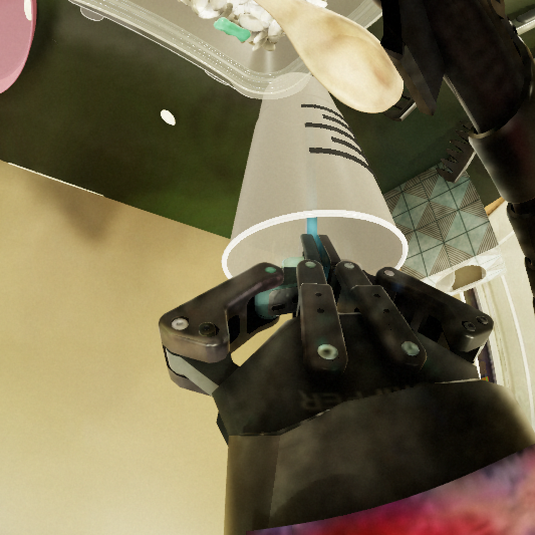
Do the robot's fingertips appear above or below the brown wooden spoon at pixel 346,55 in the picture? The robot's fingertips appear below the brown wooden spoon at pixel 346,55 in the picture.
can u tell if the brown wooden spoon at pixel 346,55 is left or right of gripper It's right for the brown wooden spoon at pixel 346,55.
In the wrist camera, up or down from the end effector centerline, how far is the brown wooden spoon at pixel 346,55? The brown wooden spoon at pixel 346,55 is 11.8 cm up.
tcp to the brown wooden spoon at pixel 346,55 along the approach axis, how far 1.8 cm more.
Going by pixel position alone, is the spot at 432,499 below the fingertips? Yes.
